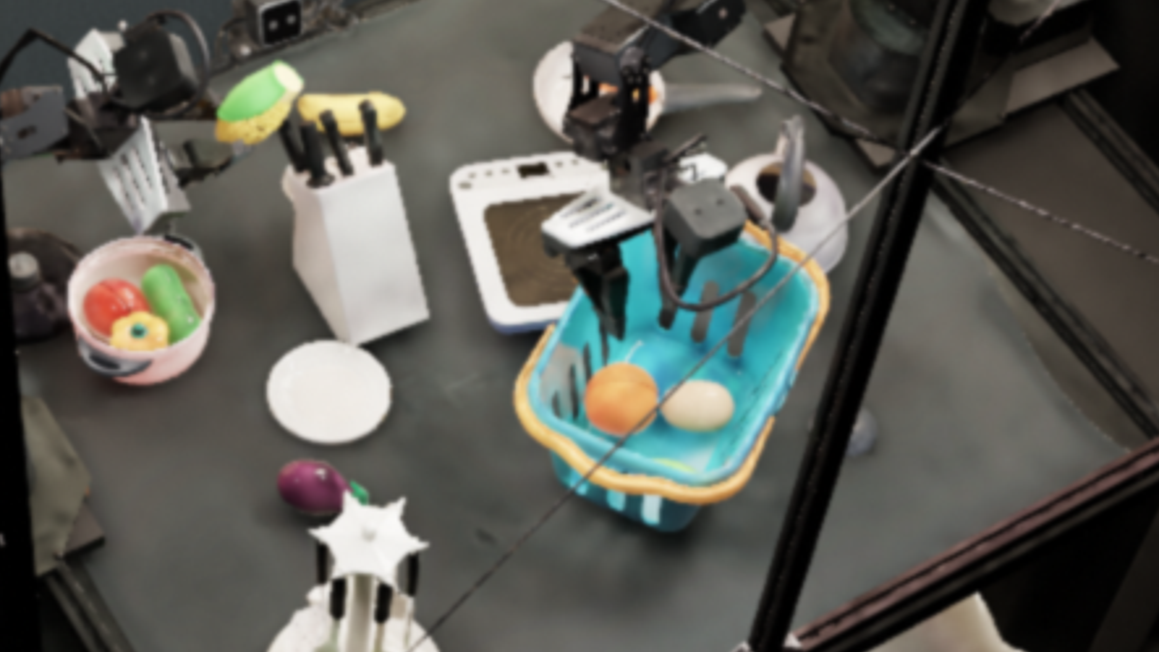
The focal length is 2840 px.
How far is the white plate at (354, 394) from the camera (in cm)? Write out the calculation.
Real size ~ 10.1 cm
Edge pixels: (266, 391), (391, 391)
Apparent size = 391 - 266 = 125 px
Distance from the camera = focal length * real size / apparent size = 2840 * 10.1 / 125 = 229.5 cm
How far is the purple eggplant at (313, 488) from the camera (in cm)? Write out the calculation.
Real size ~ 6.8 cm
Edge pixels: (277, 488), (363, 488)
Apparent size = 363 - 277 = 86 px
Distance from the camera = focal length * real size / apparent size = 2840 * 6.8 / 86 = 224.6 cm
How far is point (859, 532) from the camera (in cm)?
228.8
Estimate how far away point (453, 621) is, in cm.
220.1
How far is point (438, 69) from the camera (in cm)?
253.2
